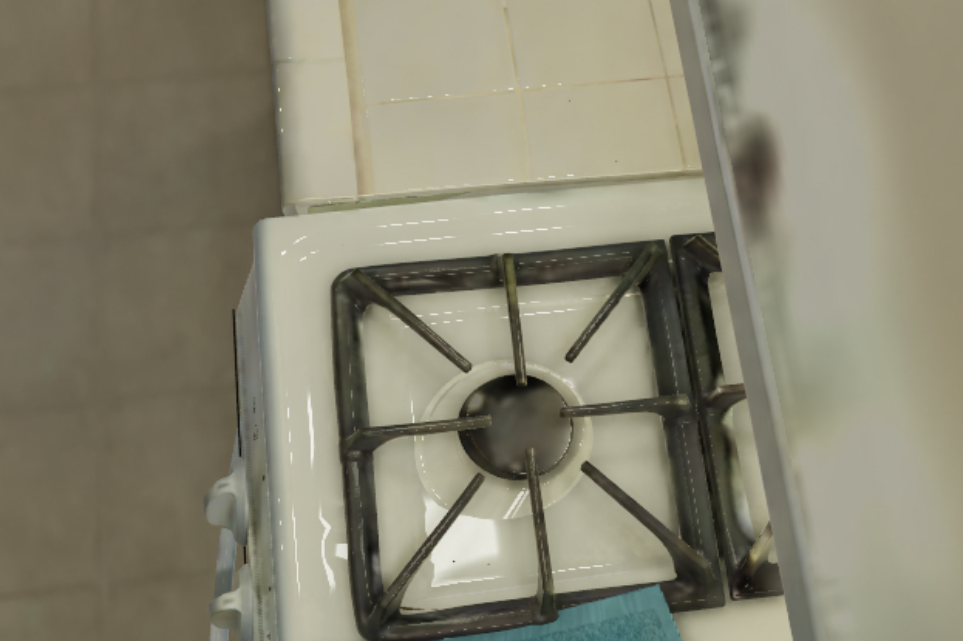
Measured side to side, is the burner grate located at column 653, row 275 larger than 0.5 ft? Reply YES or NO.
YES
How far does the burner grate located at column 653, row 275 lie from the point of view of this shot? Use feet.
4.1
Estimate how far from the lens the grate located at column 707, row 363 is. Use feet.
4.0
